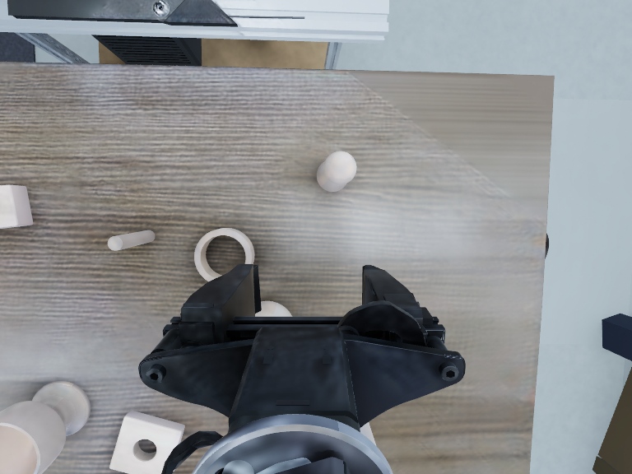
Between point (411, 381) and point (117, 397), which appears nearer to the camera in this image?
point (411, 381)

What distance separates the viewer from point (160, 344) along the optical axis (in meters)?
0.12

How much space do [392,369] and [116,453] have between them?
26.2cm

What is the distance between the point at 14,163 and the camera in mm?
257

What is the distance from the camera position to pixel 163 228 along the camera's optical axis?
0.27 meters

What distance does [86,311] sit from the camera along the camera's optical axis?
0.27 meters

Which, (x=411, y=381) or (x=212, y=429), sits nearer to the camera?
(x=411, y=381)

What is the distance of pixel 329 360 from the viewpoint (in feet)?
0.31

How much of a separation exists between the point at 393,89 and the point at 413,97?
0.02 m

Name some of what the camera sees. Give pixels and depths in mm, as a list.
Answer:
- wooden ring [199,248]: 252 mm
- thin wooden dowel [116,244]: 215 mm

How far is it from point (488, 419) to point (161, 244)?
291 millimetres

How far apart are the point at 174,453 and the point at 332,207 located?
0.20 meters

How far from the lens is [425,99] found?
26.6 centimetres

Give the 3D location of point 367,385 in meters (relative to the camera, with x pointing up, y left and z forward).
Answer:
(-0.047, -0.016, 0.112)

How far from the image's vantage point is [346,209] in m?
0.27

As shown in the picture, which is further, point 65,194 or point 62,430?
point 65,194

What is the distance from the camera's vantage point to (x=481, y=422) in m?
0.29

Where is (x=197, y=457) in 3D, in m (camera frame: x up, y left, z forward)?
(-0.173, 0.093, 0.280)
